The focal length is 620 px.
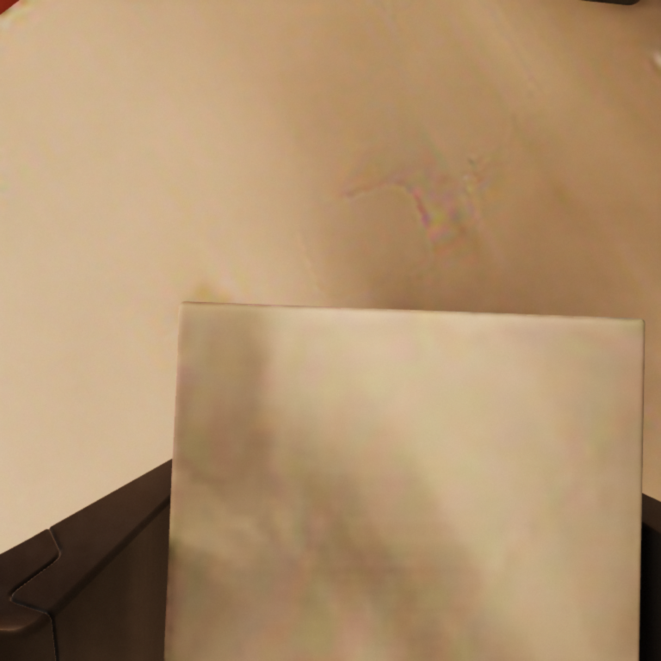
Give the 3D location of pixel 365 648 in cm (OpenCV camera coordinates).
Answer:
(0.4, 3.9, 7.6)

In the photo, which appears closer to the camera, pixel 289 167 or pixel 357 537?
pixel 357 537

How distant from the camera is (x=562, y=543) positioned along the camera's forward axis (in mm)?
77

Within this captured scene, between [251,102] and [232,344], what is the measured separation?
12.8cm

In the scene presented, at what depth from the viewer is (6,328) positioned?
179 millimetres

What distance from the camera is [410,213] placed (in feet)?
0.607

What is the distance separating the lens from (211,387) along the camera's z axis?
76 mm

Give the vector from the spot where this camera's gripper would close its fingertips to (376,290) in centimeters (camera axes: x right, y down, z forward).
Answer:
(0.7, -3.9, 7.5)

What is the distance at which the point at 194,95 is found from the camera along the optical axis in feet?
0.599

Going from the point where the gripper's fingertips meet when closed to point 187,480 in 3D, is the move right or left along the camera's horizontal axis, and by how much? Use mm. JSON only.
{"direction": "left", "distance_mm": 24}

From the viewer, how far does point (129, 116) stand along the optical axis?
18.2 centimetres

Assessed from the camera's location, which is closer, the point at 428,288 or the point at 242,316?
the point at 242,316

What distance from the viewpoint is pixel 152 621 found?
0.263 feet

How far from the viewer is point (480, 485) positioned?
7.7cm

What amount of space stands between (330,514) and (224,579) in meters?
0.015

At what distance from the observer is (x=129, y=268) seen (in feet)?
0.593

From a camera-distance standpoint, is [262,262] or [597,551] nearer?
[597,551]

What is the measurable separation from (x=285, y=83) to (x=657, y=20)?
0.381 feet

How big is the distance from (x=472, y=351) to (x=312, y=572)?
0.034 metres

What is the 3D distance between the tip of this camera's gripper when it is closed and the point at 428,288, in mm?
89

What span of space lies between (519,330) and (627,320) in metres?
0.014

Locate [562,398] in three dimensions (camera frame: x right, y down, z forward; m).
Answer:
(0.029, 0.009, 0.078)

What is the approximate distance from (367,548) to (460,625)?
1.5 cm

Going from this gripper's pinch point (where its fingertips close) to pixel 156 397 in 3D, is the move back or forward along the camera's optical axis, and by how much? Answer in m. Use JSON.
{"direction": "forward", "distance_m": 0.072}

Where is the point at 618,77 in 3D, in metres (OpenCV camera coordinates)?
(0.088, -0.078, 0.189)
